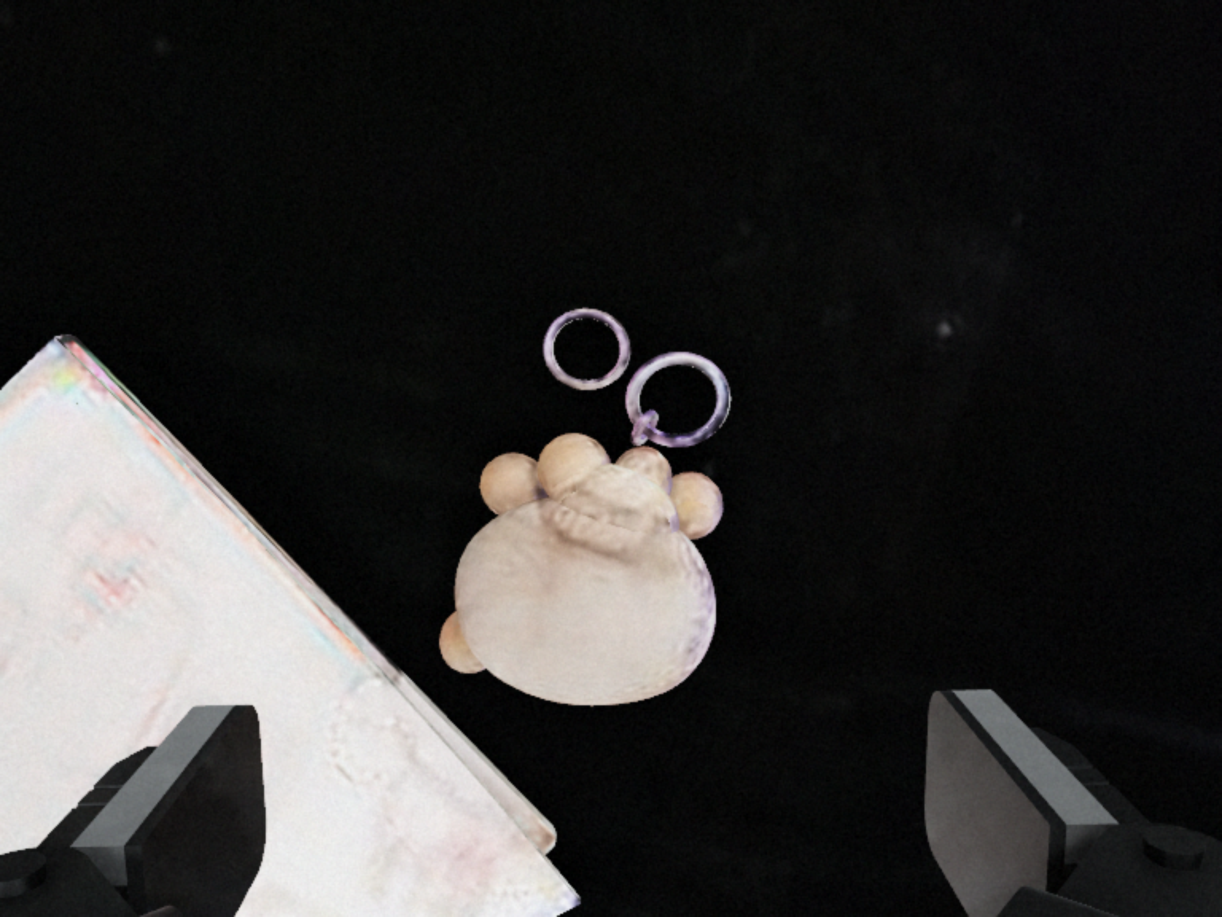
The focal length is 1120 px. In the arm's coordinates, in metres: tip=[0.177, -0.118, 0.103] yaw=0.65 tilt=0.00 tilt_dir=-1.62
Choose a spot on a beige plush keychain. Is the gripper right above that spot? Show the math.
Beige plush keychain: at (535, 578)
Where the gripper would land: (591, 519)
Gap right in the picture ≈ -0.013 m
Gap up in the picture ≈ -0.014 m
Picture right, in the arm's axes = (cos(yaw), sin(yaw)) = (cos(0.65), sin(0.65)) = (0.796, 0.605)
Picture up, in the arm's axes = (-sin(yaw), cos(yaw)) = (-0.605, 0.796)
Move = gap right × picture right + gap up × picture up = -0.013 × (0.796, 0.605) + (-0.014) × (-0.605, 0.796) = (-0.002, -0.019) m
Goal = tip + move = (0.177, -0.118) + (-0.002, -0.019) = (0.175, -0.137) m
Length of the move = √((-0.002)² + (-0.019)²) = 0.019 m
Lined up (within 0.02 m)? 0.019 < 0.02, so yes
